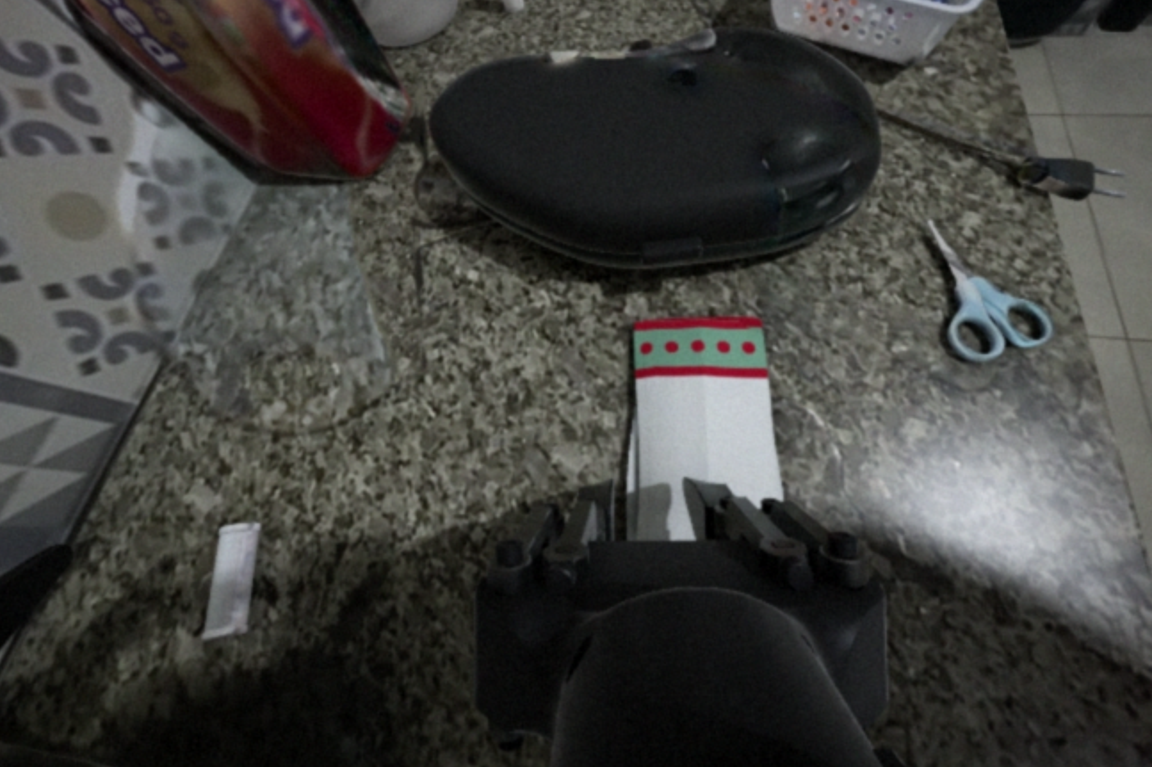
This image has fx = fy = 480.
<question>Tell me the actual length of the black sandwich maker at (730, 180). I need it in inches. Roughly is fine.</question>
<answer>9 in</answer>
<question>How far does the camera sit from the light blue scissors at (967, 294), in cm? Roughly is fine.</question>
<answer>28 cm</answer>
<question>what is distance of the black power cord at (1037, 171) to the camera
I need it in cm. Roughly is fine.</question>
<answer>30 cm</answer>
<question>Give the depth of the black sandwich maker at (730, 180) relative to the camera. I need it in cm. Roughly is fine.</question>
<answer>25 cm</answer>
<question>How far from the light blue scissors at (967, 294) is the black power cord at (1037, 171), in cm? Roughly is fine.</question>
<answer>10 cm</answer>
